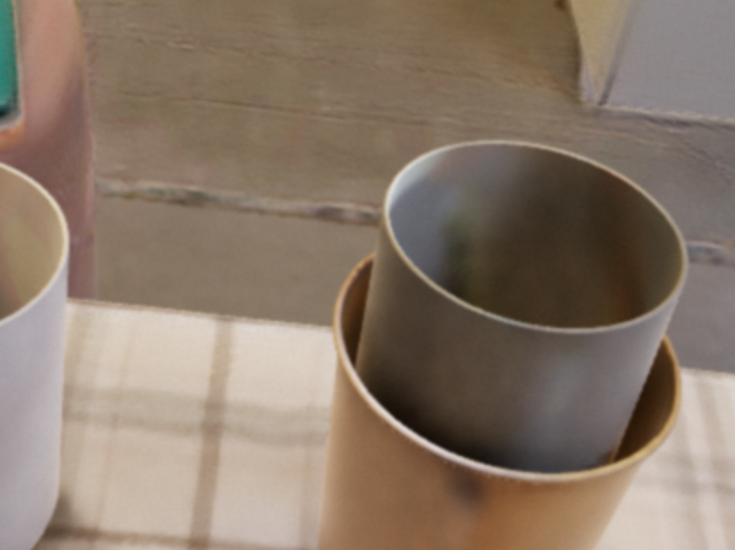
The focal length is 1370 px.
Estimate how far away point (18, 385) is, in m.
0.33
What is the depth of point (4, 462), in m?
0.35
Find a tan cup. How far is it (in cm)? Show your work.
Position in the image: (437, 531)
Endpoints: (326, 435), (614, 516)
Apparent span = sqrt((614 - 326)^2 + (516 - 435)^2) = 299 px
Physical span ≈ 7.5 cm
Distance = focal length * physical span / apparent span = 1370 * 7.5 / 299 = 34.4 cm
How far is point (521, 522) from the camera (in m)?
0.33
